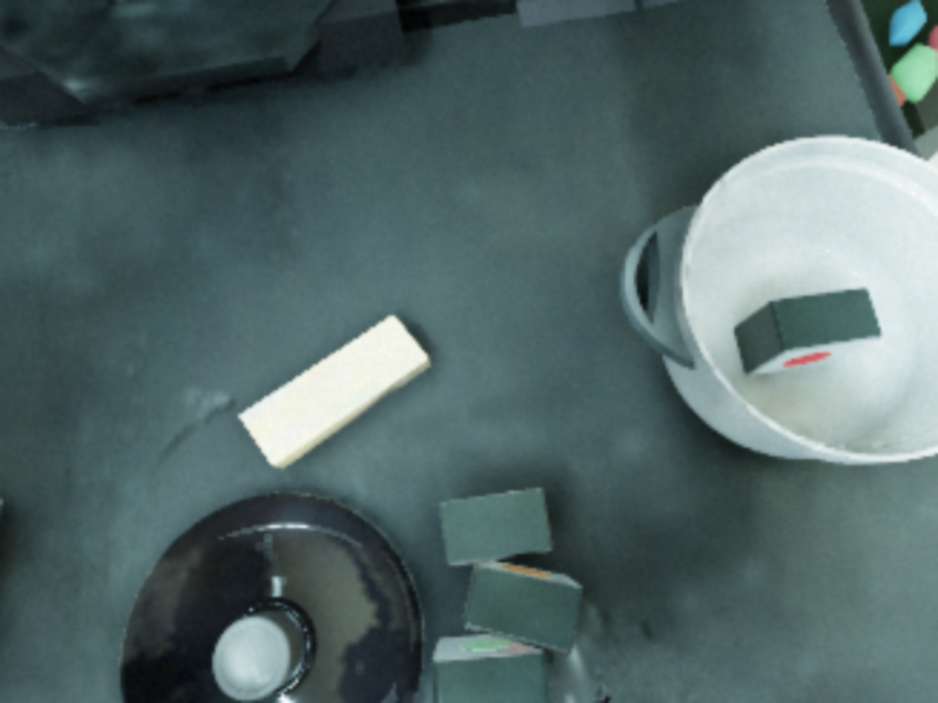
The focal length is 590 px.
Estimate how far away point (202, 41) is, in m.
0.24
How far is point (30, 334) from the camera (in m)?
0.26
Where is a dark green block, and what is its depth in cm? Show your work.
Position in the image: (486, 698)
Opposite edges: (433, 685), (547, 676)
Size in the image = √((547 − 433)² + (685 − 676)²) = 114 px
True size ≈ 3.7 cm
Distance from the camera = focal length × true size ÷ size in the image = 590 × 3.7 ÷ 114 = 19.1 cm
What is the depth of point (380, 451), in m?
0.25
